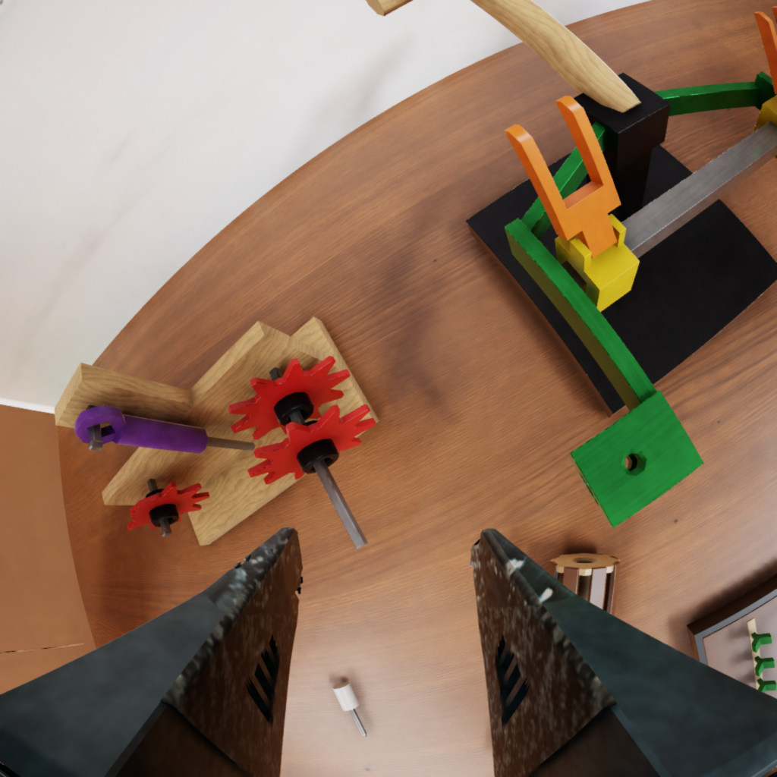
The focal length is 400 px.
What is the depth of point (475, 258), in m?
0.292
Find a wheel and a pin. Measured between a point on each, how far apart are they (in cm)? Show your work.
Wheel: pixel (285, 454), depth ≈ 21.9 cm
Pin: pixel (344, 690), depth ≈ 25.3 cm
Difference in the image plane ≈ 20.3 cm
Depth difference = 25.3 - 21.9 = 3.4 cm
Distance = √(difference in the image plane² + depth difference²) = √(20.3² + 3.4²) = 20.6 cm
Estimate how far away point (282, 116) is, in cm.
33.1
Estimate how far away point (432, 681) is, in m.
0.241
